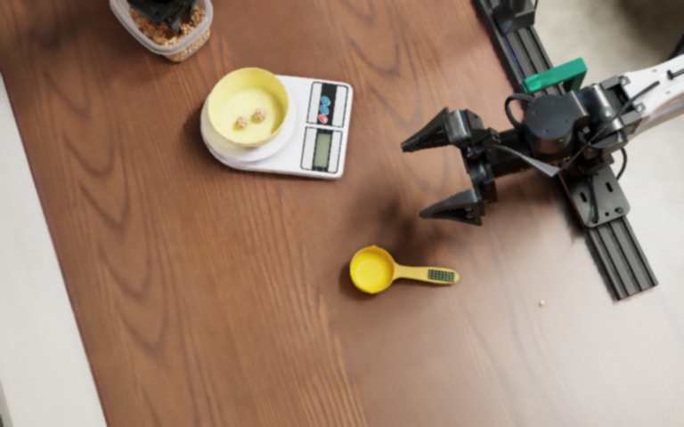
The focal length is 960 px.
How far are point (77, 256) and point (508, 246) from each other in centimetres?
63.8

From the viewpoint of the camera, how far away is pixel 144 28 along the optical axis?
1.486 m

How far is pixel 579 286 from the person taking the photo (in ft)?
4.498

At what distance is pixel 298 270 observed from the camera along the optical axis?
4.619ft

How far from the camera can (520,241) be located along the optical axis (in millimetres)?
1396

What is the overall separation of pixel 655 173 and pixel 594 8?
43.3 cm

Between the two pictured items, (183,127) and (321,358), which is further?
(183,127)

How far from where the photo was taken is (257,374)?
53.93 inches

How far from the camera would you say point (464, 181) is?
4.682 ft

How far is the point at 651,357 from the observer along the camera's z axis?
133.6cm

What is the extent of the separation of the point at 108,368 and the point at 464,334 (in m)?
0.515

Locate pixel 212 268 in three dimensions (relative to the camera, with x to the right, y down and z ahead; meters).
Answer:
(-0.191, 0.081, 1.419)

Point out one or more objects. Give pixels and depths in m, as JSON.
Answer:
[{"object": "yellow measuring scoop", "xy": [370, 263], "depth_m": 1.398}, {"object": "pale yellow bowl", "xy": [257, 85], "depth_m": 1.442}]

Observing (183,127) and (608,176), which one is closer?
(608,176)

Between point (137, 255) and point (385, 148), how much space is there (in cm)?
40.4

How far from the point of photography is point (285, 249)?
1.418 meters

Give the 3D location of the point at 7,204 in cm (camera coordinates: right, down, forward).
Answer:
(-45.4, -1.3, 130.6)
